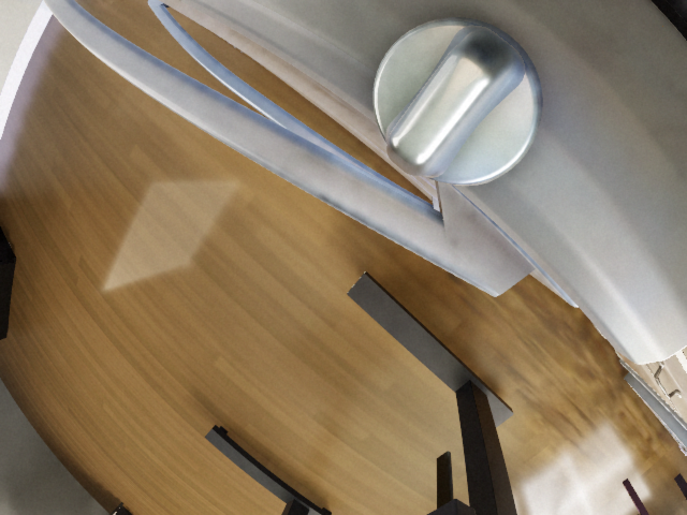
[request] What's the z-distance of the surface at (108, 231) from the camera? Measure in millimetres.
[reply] 1234 mm
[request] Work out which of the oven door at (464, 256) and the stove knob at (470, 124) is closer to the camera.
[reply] the stove knob
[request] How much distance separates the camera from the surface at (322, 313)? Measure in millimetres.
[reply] 1091 mm
